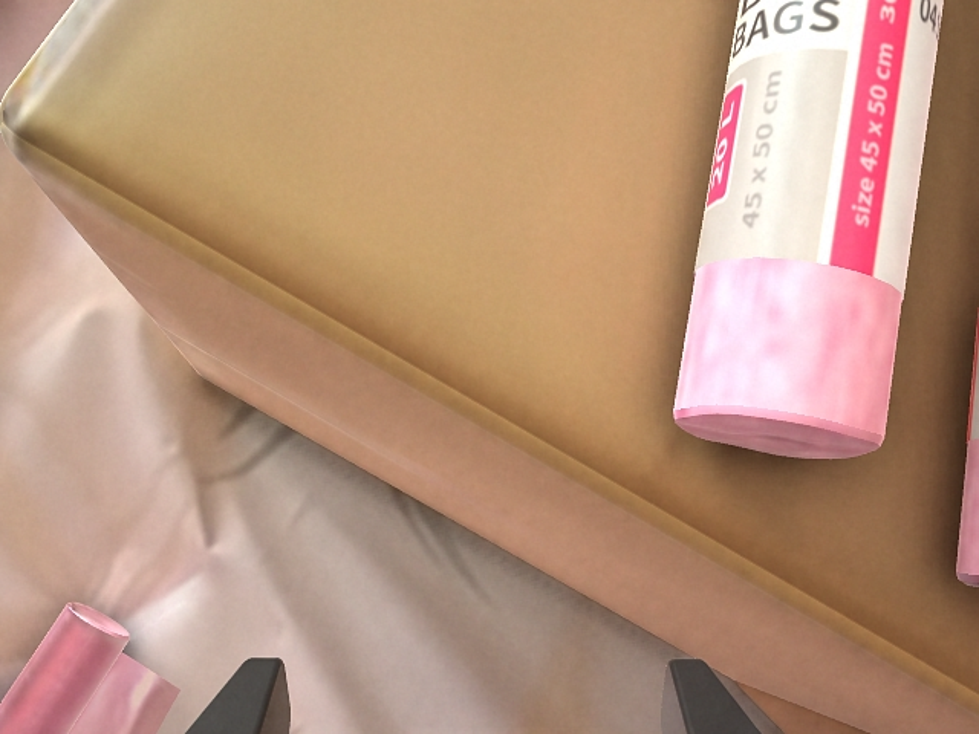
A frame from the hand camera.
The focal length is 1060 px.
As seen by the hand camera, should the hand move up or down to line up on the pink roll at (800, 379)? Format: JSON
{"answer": "up"}
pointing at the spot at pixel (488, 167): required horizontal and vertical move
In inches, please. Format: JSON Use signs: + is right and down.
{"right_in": 0.1, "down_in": -1.6}
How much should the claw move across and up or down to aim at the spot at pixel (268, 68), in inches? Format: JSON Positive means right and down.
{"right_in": -1.2, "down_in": -2.1}
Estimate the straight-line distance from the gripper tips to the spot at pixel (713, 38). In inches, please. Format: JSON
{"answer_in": 4.1}
